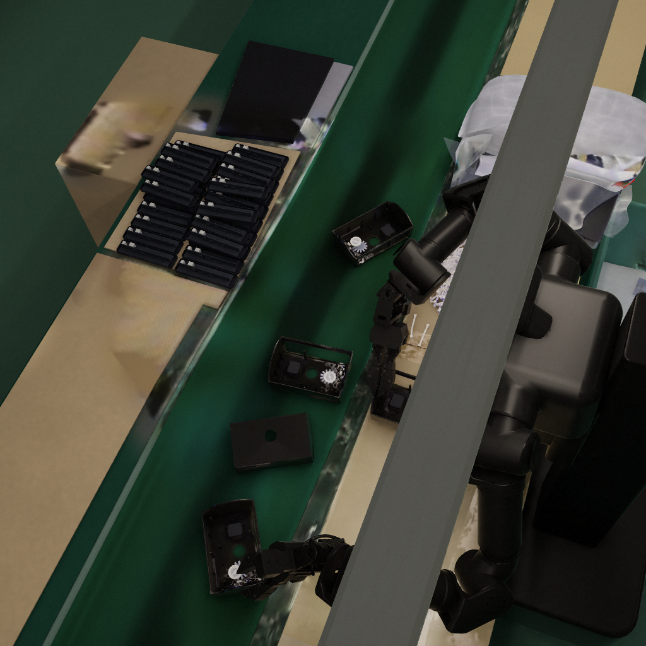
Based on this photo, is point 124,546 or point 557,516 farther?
point 557,516

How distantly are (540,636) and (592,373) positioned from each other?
4.248 feet

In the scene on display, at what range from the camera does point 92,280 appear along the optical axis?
232.1cm

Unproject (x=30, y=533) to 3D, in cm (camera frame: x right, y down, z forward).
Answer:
(-69.9, 50.3, 196.0)

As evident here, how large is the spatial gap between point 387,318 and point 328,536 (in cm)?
51.7

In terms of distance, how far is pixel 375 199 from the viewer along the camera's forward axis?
240.9 cm

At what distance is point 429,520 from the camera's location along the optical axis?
660 millimetres

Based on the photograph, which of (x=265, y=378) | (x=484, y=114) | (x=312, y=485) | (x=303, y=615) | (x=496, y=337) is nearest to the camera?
(x=496, y=337)

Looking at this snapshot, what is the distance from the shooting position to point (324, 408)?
2081 mm

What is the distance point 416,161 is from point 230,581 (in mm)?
1330

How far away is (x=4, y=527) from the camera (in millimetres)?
1972

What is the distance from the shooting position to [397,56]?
2.705 m

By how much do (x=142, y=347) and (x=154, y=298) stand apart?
0.512 ft

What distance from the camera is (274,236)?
2.365 meters

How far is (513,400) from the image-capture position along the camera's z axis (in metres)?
1.508

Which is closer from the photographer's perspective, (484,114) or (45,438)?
(45,438)

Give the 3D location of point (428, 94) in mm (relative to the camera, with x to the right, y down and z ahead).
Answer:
(336, -728, 2609)

